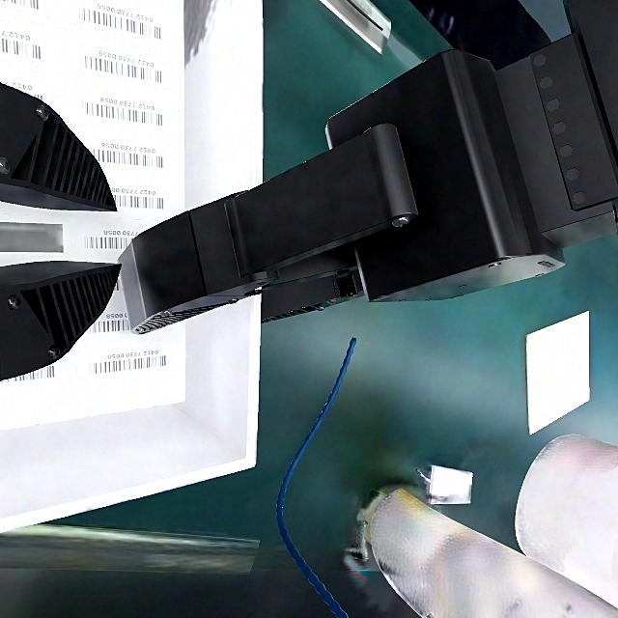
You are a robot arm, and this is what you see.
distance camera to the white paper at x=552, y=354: 47.7 cm
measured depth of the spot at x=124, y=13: 19.2 cm
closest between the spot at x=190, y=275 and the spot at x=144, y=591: the spot at x=190, y=275
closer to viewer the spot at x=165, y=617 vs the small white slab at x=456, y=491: the spot at x=165, y=617
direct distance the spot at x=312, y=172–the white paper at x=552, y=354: 42.2 cm
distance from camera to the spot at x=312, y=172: 13.1 cm
